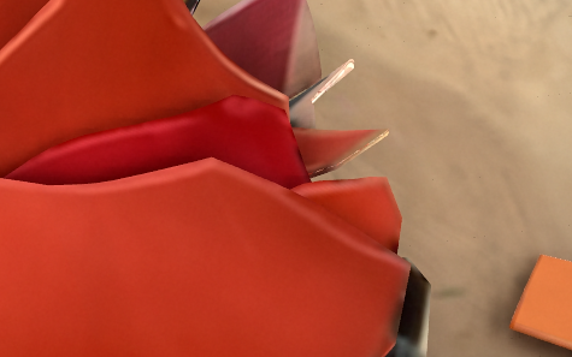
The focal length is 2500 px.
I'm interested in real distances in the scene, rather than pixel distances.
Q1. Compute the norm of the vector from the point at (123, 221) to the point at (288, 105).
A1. 5.0 centimetres

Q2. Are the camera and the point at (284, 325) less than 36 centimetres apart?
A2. no

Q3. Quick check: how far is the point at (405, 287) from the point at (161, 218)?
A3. 4.8 centimetres

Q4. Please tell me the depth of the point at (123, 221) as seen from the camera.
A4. 46.7 centimetres

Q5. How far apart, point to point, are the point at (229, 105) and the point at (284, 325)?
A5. 5.0 centimetres

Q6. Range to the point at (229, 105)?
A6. 48.9 centimetres

